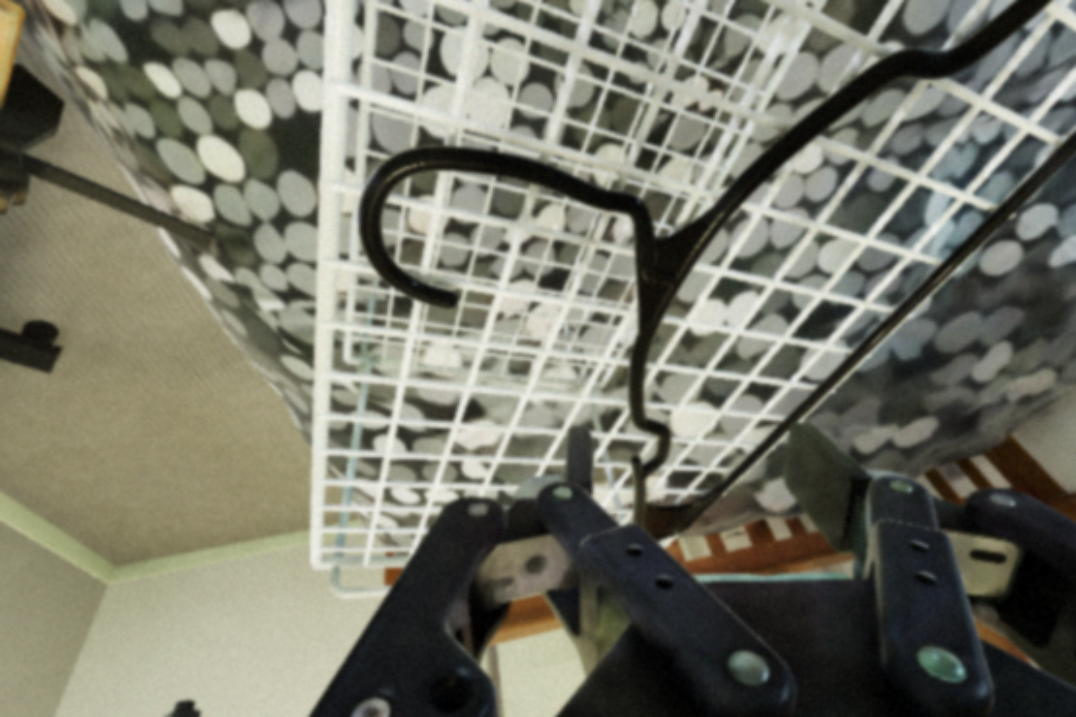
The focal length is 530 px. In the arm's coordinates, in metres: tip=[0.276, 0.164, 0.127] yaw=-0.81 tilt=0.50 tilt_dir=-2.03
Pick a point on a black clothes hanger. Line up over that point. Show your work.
Black clothes hanger: at (675, 256)
Where the gripper would land: (630, 319)
Gap right in the image ≈ 0.012 m
Gap up in the image ≈ 0.033 m
Image right, in the arm's axes = (cos(yaw), sin(yaw)) = (cos(-0.81), sin(-0.81)) = (0.689, -0.724)
Image up, in the arm's axes = (-sin(yaw), cos(yaw)) = (0.724, 0.689)
Move = gap right · image right + gap up · image up = 0.012 · (0.689, -0.724) + 0.033 · (0.724, 0.689) = (0.032, 0.014) m
Target = tip + move = (0.276, 0.164) + (0.032, 0.014) = (0.308, 0.178) m
Length of the move = √(0.032² + 0.014²) = 0.035 m
Lined up before moving (within 0.02 m)? 0.035 ≥ 0.02, so no
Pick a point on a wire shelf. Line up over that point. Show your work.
Wire shelf: at (427, 20)
Where the gripper would land: (630, 319)
Gap right in the image ≈ -0.067 m
Gap up in the image ≈ 0.067 m
Image right, in the arm's axes = (cos(yaw), sin(yaw)) = (cos(-0.81), sin(-0.81)) = (0.689, -0.724)
Image up, in the arm's axes = (-sin(yaw), cos(yaw)) = (0.724, 0.689)
Move = gap right · image right + gap up · image up = -0.067 · (0.689, -0.724) + 0.067 · (0.724, 0.689) = (0.002, 0.095) m
Target = tip + move = (0.276, 0.164) + (0.002, 0.095) = (0.278, 0.259) m
Length of the move = √(0.002² + 0.095²) = 0.095 m
Lined up before moving (within 0.02 m)? 0.095 ≥ 0.02, so no
